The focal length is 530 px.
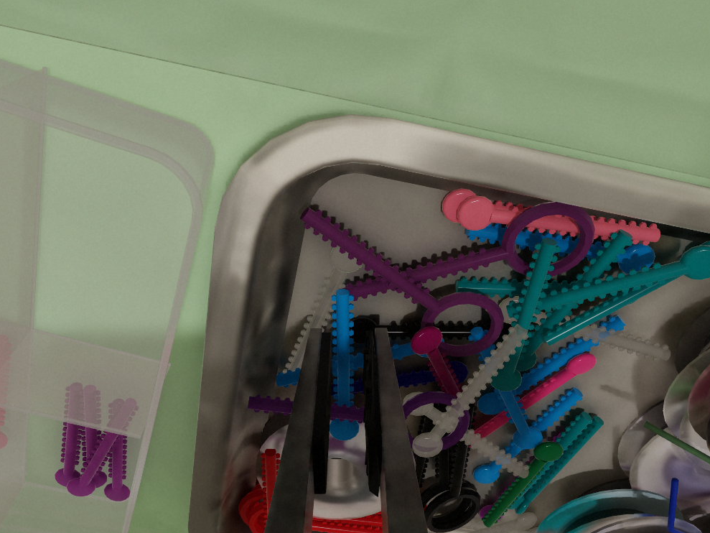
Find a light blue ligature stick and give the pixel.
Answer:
(344,364)

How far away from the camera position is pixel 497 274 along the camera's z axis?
0.573 feet

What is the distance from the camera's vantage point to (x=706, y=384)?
0.545ft

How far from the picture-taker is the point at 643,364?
0.645ft

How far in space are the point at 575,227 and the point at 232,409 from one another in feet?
0.40

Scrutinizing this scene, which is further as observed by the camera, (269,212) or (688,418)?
(688,418)

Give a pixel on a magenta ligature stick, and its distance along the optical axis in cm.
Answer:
(425, 343), 17.0 cm

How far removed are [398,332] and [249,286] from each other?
58 millimetres

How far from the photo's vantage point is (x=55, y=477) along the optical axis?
0.22 metres

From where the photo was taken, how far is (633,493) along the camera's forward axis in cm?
21.6

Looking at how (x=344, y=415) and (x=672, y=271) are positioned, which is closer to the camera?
(x=672, y=271)

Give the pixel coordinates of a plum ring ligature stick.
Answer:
(505, 252)

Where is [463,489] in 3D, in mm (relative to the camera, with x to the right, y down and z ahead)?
(45, 93, 224)

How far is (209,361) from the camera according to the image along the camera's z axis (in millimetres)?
163

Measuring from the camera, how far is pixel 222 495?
20.2cm

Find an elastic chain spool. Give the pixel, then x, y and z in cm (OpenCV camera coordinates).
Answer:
(709, 402), at (11.3, 4.3, 17.0)

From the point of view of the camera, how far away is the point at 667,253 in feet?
0.56

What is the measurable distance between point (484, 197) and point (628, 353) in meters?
0.09

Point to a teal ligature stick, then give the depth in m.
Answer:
[611,255], 0.160 m

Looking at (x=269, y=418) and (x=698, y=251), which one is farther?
(x=269, y=418)

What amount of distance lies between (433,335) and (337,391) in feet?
0.14

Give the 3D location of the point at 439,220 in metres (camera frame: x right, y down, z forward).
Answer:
(0.026, -0.014, 0.164)
